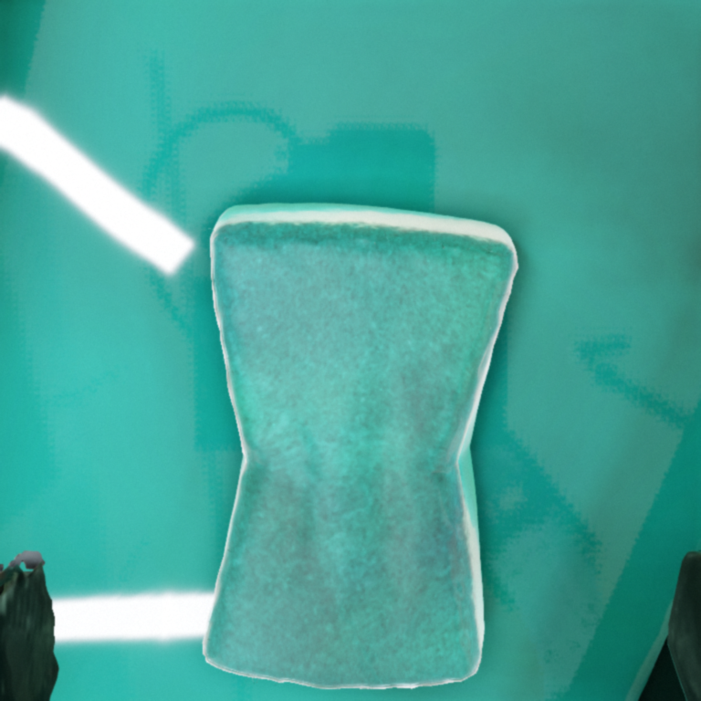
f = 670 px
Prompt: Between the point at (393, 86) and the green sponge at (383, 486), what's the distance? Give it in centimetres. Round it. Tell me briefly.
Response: approx 7 cm

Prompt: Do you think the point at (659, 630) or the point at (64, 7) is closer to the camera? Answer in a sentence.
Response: It looks like the point at (64, 7) is nearer.

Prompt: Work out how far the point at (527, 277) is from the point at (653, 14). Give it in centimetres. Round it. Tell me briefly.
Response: roughly 5 cm

